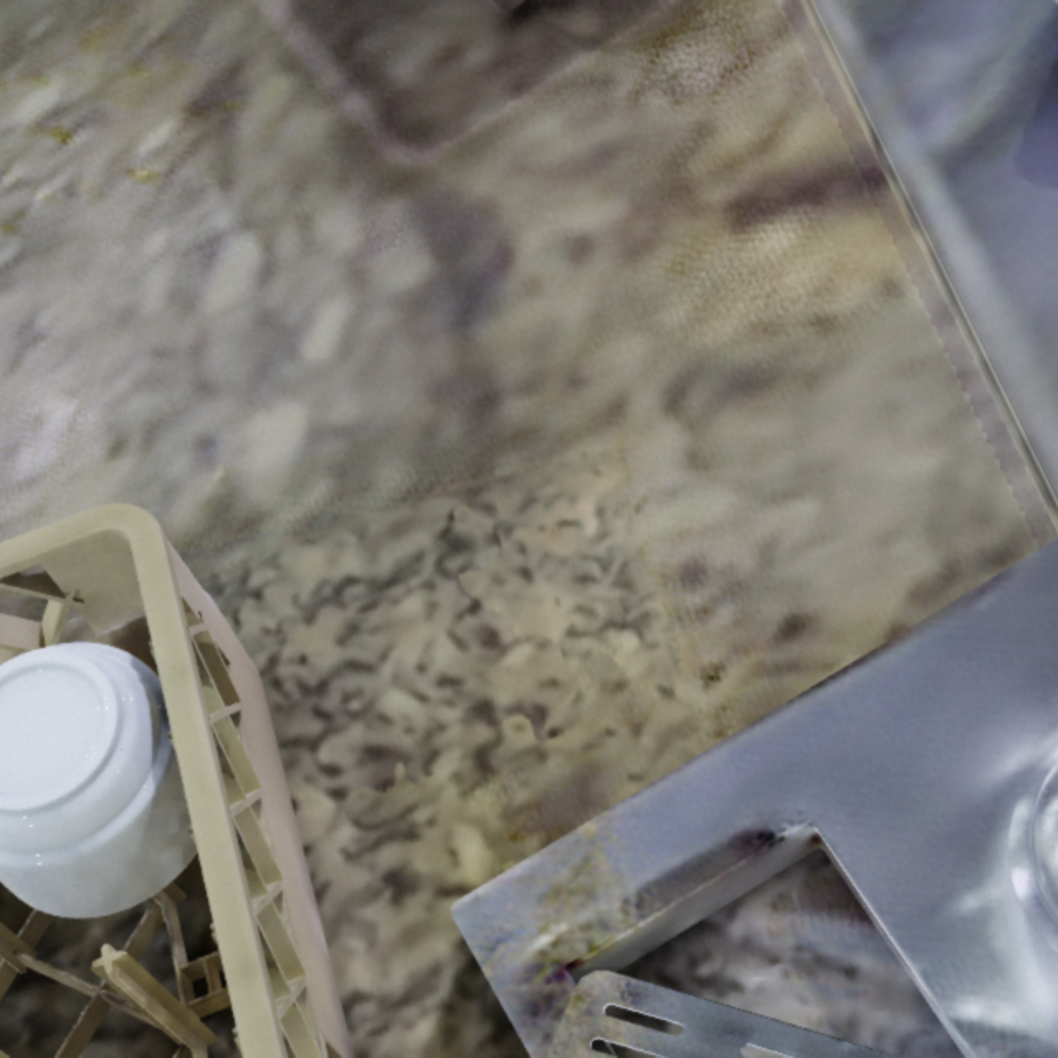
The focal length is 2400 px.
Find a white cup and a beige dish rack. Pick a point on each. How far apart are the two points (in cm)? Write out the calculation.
White cup: pixel (86, 810), depth ~ 77.6 cm
Beige dish rack: pixel (242, 784), depth ~ 82.4 cm
Difference in the image plane ~ 4.1 cm
Depth difference = 82.4 - 77.6 = 4.8 cm
Distance = sqrt(difference in the image plane**2 + depth difference**2) = sqrt(4.1**2 + 4.8**2) = 6.3 cm
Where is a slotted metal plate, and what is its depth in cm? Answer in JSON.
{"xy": [739, 1030], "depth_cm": 76.2}
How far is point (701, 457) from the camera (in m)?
0.93
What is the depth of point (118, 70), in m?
1.11
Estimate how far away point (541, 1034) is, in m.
0.78
